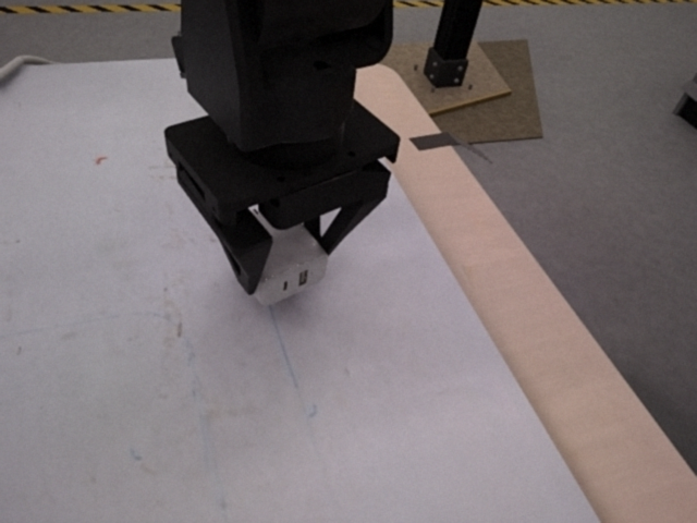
The surface at (264,220) and the surface at (308,505) are 16.5cm apart.
The range from the camera to the surface at (676,433) is 118.6cm.
Checking the surface at (264,220) against the surface at (308,505), the farther from the camera turns out to be the surface at (264,220).
